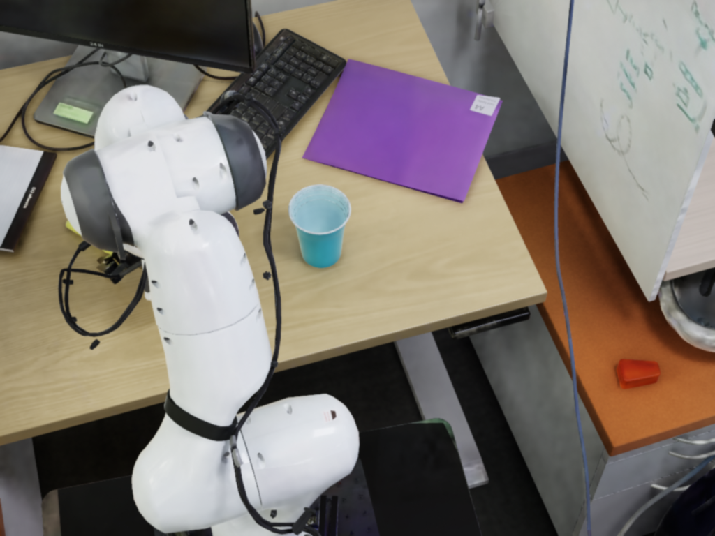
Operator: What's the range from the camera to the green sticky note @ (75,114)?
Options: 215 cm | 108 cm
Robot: 215 cm
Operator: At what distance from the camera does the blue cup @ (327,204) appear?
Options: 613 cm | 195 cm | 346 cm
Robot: 195 cm
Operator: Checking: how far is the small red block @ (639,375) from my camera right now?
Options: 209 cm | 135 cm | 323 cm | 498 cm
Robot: 209 cm
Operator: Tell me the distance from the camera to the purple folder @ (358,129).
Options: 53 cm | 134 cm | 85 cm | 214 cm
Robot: 214 cm
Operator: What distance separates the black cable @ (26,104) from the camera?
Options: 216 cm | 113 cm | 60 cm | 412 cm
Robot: 216 cm
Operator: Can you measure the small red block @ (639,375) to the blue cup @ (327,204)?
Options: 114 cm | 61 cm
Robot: 61 cm
